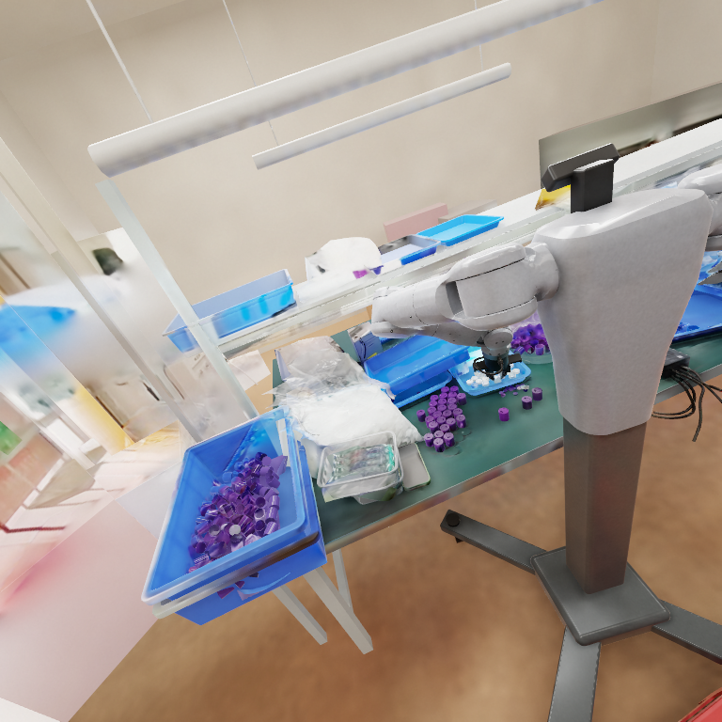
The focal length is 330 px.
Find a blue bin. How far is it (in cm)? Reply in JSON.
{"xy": [254, 304], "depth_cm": 96.2}
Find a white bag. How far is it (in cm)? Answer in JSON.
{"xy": [341, 266], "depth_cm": 107.8}
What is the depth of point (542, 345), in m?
1.16
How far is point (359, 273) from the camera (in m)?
1.10
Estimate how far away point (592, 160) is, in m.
0.52
